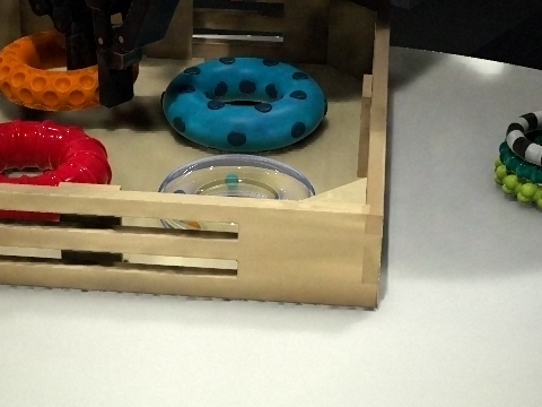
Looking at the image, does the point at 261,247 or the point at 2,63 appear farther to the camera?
the point at 2,63

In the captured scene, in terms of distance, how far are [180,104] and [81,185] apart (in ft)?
0.528

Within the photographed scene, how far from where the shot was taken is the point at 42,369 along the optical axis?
2.186ft

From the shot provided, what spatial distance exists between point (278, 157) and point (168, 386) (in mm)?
227

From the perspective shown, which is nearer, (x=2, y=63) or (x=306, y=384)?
(x=306, y=384)

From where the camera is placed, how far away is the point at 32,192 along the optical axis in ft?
2.298

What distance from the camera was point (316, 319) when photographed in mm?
707

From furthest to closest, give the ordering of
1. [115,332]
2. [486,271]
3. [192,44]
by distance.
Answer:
[192,44] → [486,271] → [115,332]

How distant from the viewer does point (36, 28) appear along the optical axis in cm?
97.5

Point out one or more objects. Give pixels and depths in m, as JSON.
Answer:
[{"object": "blue ring", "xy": [198, 92], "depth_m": 0.866}, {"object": "orange ring", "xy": [71, 92], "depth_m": 0.854}]

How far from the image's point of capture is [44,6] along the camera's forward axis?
863 mm

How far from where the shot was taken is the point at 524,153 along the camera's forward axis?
801 millimetres

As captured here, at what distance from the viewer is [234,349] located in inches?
26.89

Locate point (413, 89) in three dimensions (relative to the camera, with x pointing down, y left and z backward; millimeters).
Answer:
(-73, -92, -945)

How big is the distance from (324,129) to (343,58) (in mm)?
88

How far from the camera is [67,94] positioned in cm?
85.4

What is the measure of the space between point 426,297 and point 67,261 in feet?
0.584

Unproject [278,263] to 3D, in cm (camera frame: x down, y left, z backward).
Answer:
(2.9, -0.4, -70.7)
